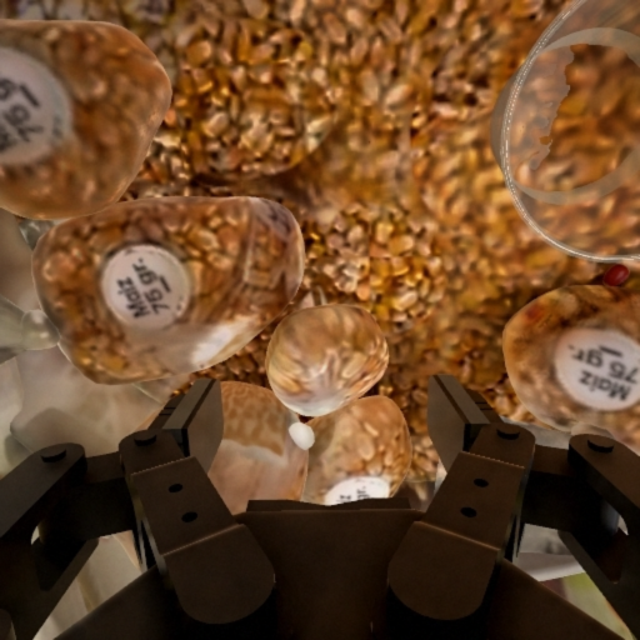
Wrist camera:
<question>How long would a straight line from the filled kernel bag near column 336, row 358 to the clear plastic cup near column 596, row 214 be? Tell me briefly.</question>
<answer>0.109 metres</answer>
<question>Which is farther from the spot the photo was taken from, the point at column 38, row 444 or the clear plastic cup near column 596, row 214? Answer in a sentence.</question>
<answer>That's the point at column 38, row 444.</answer>
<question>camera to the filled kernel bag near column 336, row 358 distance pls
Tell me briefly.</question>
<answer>Estimated at 0.185 metres.</answer>
